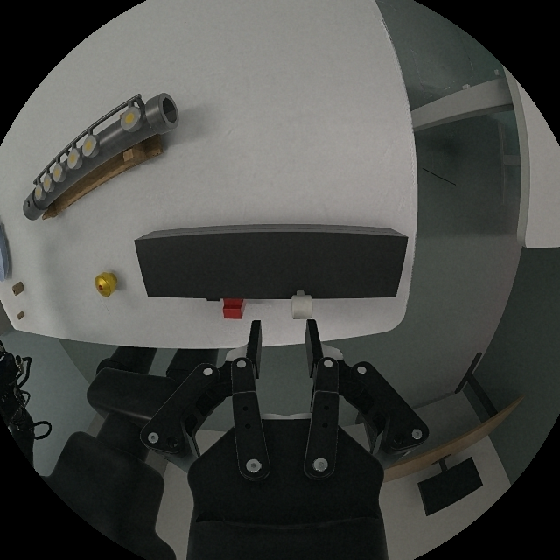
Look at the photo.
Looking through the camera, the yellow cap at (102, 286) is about 8in away.
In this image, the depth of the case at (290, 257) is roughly 7in.
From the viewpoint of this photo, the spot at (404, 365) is 55in away.
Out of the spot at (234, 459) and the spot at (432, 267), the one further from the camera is the spot at (432, 267).
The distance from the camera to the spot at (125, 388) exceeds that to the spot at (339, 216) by 6in.
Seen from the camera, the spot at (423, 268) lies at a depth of 41in.
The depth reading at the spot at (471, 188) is 32in.
